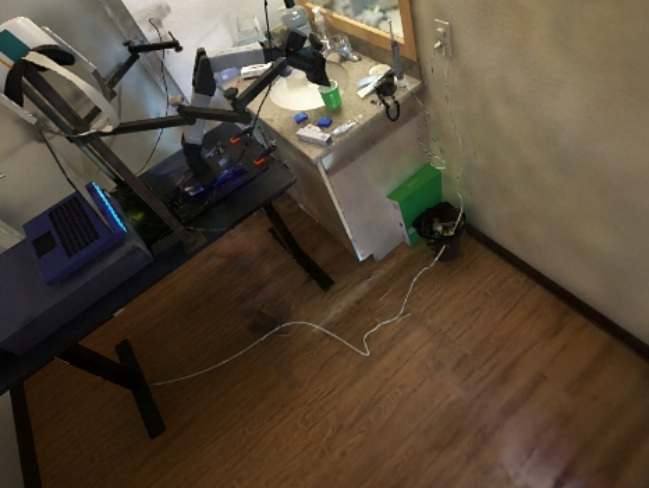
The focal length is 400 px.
I'm trying to figure out if the trash bin at pixel [447, 225] or the laptop at pixel [50, 239] is closer to the camera. Which? Answer in a sentence.
Between the trash bin at pixel [447, 225] and the laptop at pixel [50, 239], the lens is nearest to the laptop.
Checking: how far is the green box at pixel [428, 180] from my camera right now? No need to be exact. Answer in a sentence.
The green box at pixel [428, 180] lies at roughly 6 feet from the camera.
closer to camera: point [0, 275] or the cabinet at pixel [351, 241]? Answer in a sentence.
When point [0, 275] and the cabinet at pixel [351, 241] are compared by distance to the camera, the closer is point [0, 275].
Using depth, how far is point [485, 315] from the green box at pixel [428, 180]? No need to be exact. Answer in a sentence.
The segment joining point [485, 315] and the green box at pixel [428, 180] has a length of 2 feet.
distance from camera to point [485, 315]? No need to be exact. Answer in a sentence.
From the viewpoint of this photo, point [485, 315] is 6 feet away.
Identify whichever of point [518, 96] and point [591, 425] lies farther from the camera. Answer in a sentence.
Out of point [518, 96] and point [591, 425], the one further from the camera is point [591, 425].
the depth at point [57, 181]? No need to be exact. Tell me briefly.
From the lens, point [57, 181] is about 7 feet away.
